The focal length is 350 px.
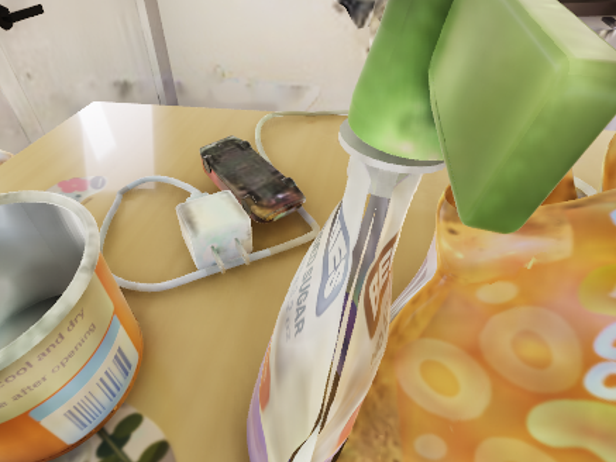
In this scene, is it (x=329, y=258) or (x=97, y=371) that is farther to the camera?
(x=97, y=371)

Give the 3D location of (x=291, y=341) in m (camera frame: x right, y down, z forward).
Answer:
(-0.004, 0.020, 0.063)

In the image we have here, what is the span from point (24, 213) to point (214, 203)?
0.280 ft

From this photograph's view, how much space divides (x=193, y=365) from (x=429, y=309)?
9.0 centimetres

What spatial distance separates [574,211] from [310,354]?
0.267 ft

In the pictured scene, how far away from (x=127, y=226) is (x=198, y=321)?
0.09 metres

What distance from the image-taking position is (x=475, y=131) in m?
0.02

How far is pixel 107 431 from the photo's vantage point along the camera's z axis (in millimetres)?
110

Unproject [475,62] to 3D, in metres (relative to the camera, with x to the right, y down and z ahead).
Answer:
(0.010, -0.010, 0.026)

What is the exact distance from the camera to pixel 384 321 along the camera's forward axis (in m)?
0.07

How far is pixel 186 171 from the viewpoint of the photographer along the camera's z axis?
0.787 feet

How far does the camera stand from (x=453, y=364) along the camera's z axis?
105mm

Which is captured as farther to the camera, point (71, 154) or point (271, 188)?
point (71, 154)

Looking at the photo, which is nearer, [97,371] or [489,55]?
[489,55]

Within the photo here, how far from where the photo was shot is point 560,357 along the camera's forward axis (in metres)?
0.10

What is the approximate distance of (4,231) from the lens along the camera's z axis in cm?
11.8

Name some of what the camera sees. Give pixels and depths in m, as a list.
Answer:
- black toy car [255, 176]: 0.202 m
- small white charger plug [219, 231]: 0.160 m
- white cable [116, 202]: 0.205 m

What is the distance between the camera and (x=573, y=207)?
0.10 m
